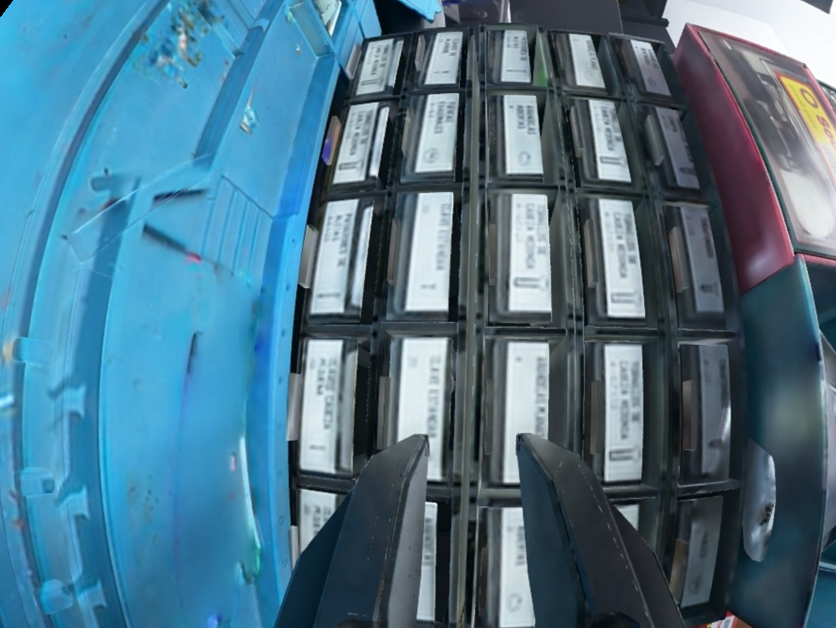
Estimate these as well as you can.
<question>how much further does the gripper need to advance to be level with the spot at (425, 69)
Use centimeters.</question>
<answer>11.3 centimeters.</answer>
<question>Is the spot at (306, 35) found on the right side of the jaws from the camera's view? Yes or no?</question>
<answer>No.</answer>
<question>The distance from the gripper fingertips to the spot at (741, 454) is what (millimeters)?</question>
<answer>98 millimeters.</answer>
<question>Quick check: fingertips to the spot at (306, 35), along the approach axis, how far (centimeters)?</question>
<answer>9.1 centimeters.</answer>
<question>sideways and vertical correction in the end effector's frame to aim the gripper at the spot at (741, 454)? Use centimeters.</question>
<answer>9.5 centimeters right, 2.2 centimeters down.</answer>
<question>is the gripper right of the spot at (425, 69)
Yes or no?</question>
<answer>Yes.</answer>
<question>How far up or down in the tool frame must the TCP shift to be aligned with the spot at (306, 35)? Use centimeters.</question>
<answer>12.9 centimeters up.</answer>
